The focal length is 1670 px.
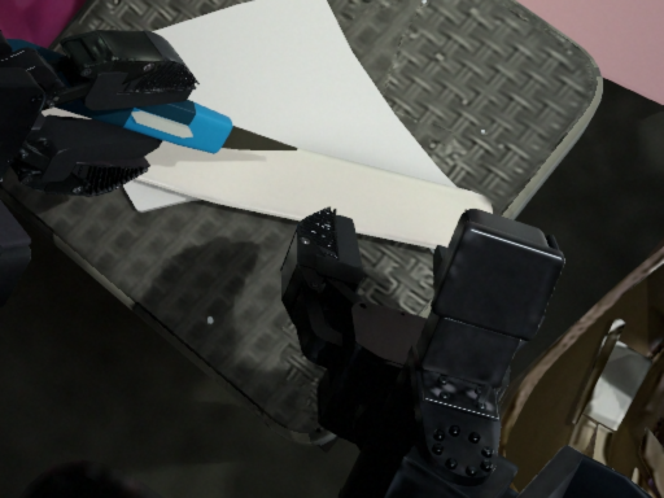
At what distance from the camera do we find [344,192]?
104.7 centimetres

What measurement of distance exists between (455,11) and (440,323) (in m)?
0.388

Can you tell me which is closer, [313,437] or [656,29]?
[313,437]

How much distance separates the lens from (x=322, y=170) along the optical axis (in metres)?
1.050

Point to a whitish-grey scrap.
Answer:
(607, 393)

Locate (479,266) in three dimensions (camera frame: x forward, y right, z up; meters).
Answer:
(0.737, 0.065, -0.008)

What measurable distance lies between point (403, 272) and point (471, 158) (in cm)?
8.6

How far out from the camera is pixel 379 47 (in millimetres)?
1085

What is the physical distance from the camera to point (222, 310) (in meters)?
1.060

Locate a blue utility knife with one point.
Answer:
(182, 122)

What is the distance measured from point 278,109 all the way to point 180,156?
0.232ft

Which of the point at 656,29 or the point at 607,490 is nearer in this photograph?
the point at 607,490

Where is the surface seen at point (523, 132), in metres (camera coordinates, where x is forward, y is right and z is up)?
(1.074, 0.123, 0.075)

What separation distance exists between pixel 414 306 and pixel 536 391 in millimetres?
122

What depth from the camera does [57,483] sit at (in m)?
1.253

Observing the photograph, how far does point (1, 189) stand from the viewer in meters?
1.080

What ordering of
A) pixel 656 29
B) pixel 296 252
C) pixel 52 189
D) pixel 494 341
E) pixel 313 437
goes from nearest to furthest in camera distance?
pixel 494 341 < pixel 296 252 < pixel 52 189 < pixel 313 437 < pixel 656 29

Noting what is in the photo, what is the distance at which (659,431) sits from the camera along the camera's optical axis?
3.662ft

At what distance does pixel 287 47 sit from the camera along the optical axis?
108.0cm
